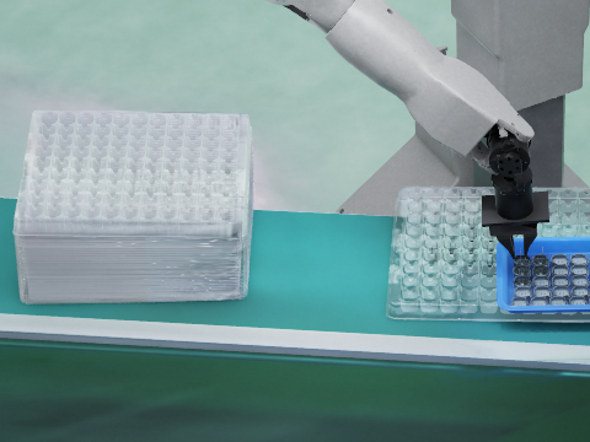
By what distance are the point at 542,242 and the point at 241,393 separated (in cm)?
54.5

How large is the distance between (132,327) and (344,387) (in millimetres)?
360

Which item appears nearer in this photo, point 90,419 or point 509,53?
point 90,419

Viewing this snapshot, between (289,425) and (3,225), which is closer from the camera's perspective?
(289,425)

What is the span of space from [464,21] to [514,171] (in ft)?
1.763

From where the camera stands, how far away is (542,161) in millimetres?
4177

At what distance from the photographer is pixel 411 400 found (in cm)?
361.8

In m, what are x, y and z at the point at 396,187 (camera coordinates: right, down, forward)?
(0.188, -0.063, 4.468)

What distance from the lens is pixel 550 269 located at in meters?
3.776

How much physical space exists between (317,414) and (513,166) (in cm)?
47.2

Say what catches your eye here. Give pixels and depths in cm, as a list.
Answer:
- empty blister tray [223, 231]: 371.0 cm

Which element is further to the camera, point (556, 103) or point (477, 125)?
point (556, 103)

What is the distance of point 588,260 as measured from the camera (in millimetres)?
3776

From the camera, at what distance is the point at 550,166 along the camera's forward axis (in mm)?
4192

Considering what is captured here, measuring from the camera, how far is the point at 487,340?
12.125 ft

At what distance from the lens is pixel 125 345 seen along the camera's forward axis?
3.751 metres

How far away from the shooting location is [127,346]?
374.9cm

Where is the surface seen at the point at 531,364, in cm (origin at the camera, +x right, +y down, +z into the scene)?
(36.0, 21.8, 365.8)
